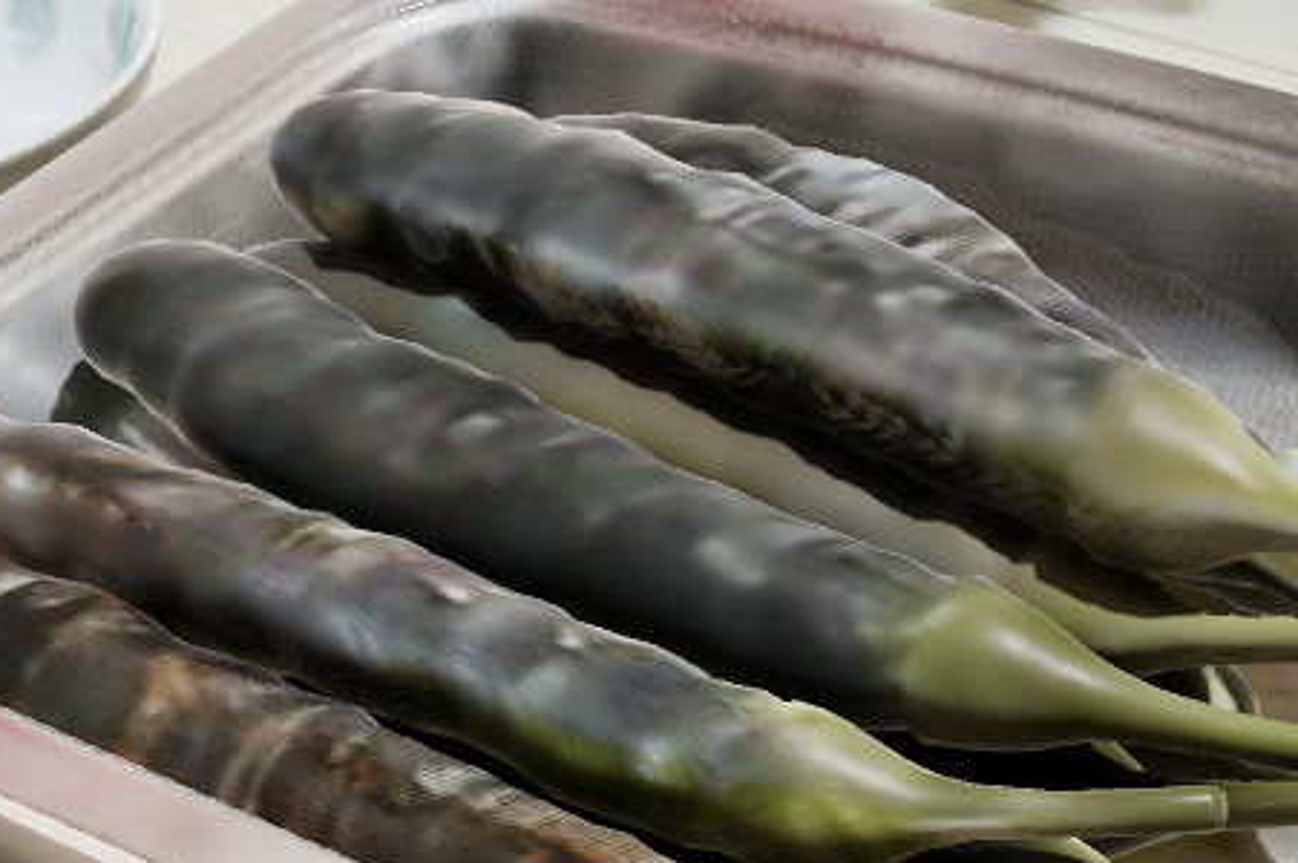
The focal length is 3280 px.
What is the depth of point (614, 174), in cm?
55.4
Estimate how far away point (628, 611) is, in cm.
50.1
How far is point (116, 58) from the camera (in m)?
0.73
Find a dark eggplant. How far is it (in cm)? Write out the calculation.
Pixel: (945, 407)
Edges: (758, 410), (835, 222)
Apparent span = √((835 − 758)² + (410 − 222)²) = 203 px
True span ≈ 3.4 cm
Depth = focal length × true span / apparent span = 3280 × 3.4 / 203 = 54.9 cm
